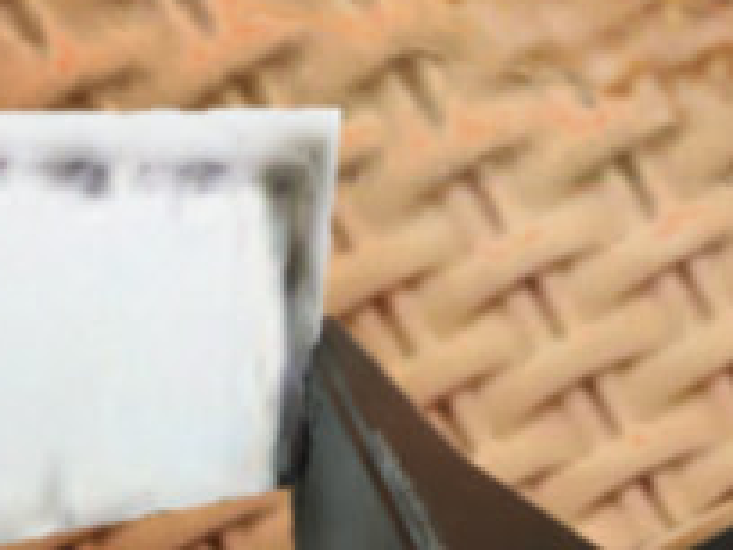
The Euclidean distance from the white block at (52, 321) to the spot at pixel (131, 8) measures 8.1 centimetres.
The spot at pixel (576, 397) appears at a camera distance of 23.9 centimetres.
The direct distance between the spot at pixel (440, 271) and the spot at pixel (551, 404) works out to 2.6 centimetres.
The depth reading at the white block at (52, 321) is 13.2 centimetres.
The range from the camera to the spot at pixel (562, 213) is 22.7 centimetres.
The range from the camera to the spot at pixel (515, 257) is 22.8 centimetres.
